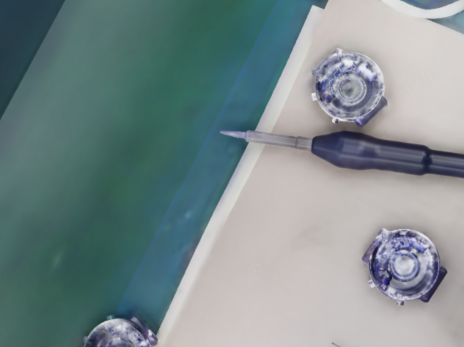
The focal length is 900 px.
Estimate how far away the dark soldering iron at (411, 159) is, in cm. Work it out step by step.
Real span ≈ 2.0 cm
Edges: (410, 174), (414, 143)
Apparent span = √((414 - 410)² + (174 - 143)²) = 31 px
Distance = focal length × real span / apparent span = 900 × 2.0 / 31 = 58.1 cm
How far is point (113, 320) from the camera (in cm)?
57.2
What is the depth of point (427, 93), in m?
0.588
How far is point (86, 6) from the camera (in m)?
0.618
